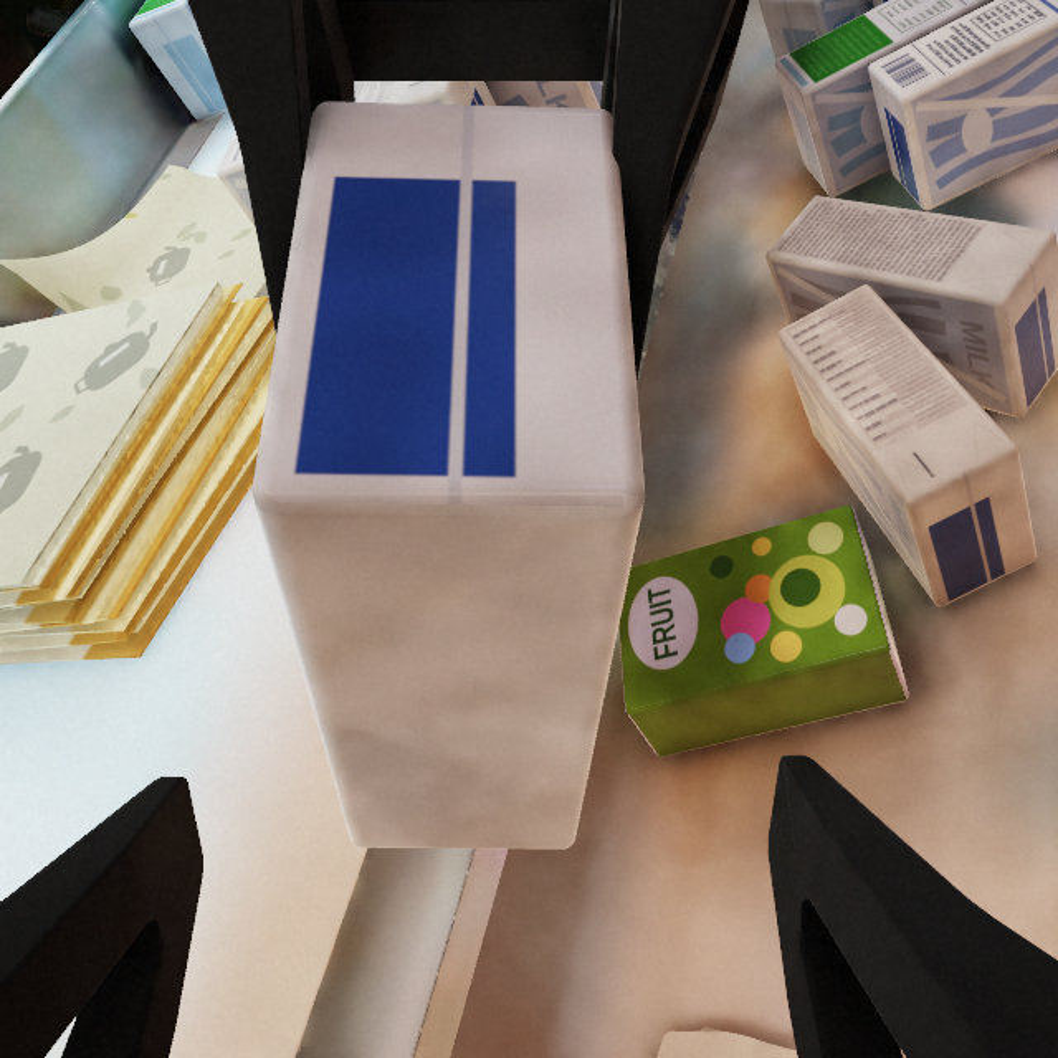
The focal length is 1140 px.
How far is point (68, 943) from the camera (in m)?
0.093
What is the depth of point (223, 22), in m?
0.136
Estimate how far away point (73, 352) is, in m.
0.468
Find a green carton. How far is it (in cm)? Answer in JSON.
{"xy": [824, 633], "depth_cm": 38.1}
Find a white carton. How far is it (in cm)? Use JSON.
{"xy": [410, 394], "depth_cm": 11.8}
